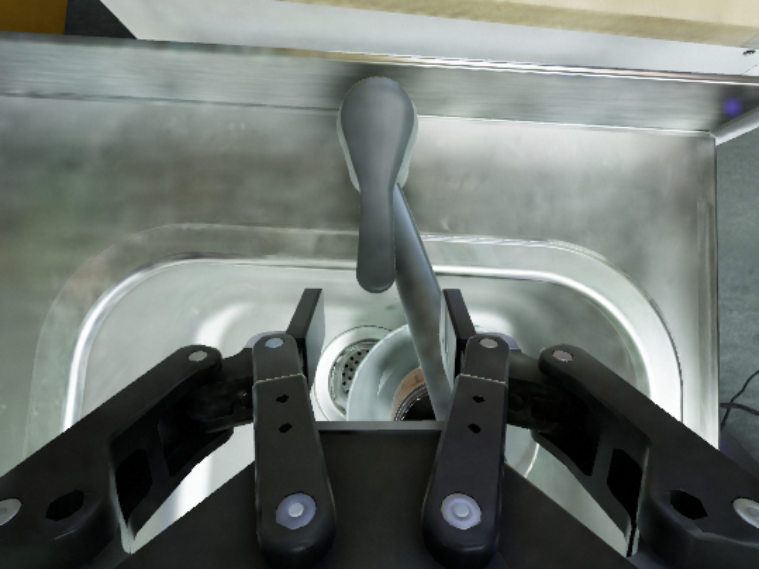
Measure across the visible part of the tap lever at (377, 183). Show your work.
Actual span ~ 11.0 cm
Edge pixels: (377, 77), (377, 292)
Span in the image = 292 - 77 = 215 px
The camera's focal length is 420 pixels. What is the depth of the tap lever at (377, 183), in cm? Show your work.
Distance = focal length * actual span / span in the image = 420 * 11.0 / 215 = 21.5 cm
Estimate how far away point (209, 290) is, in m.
0.419
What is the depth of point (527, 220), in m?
0.312
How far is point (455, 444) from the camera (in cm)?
7.6
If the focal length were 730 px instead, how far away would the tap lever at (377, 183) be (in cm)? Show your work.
Distance = focal length * actual span / span in the image = 730 * 11.0 / 215 = 37.3 cm
